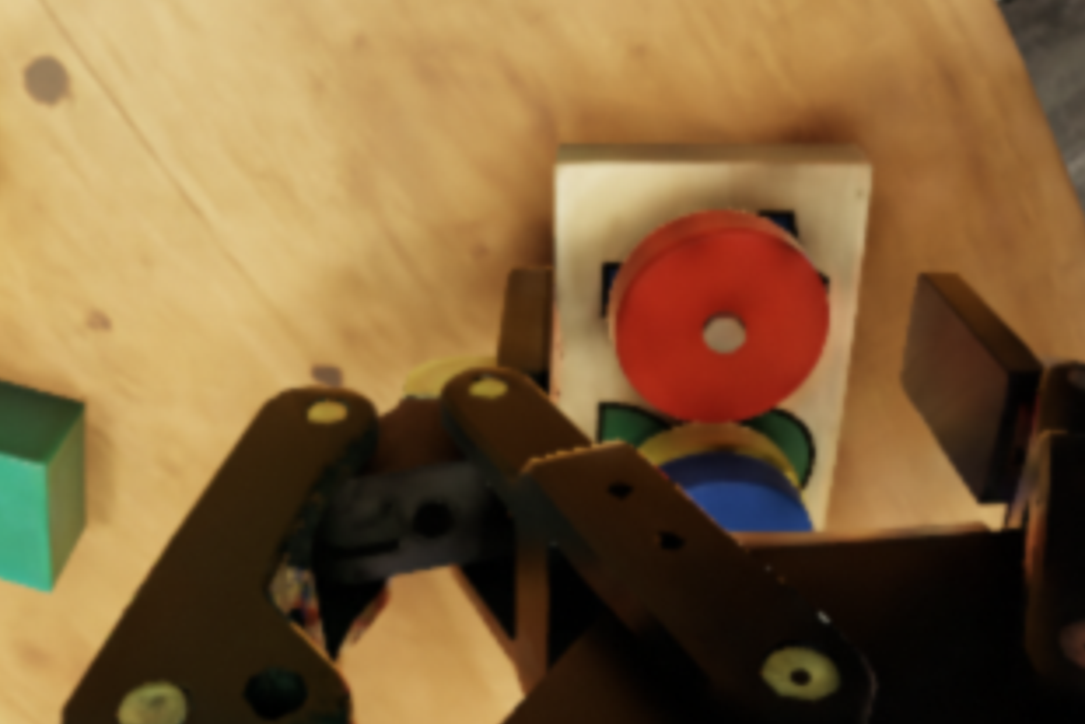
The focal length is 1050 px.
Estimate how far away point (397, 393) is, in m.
0.200
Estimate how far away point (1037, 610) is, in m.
0.078
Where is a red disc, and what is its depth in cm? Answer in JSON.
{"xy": [663, 323], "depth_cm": 17.0}
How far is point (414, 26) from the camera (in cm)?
17.1
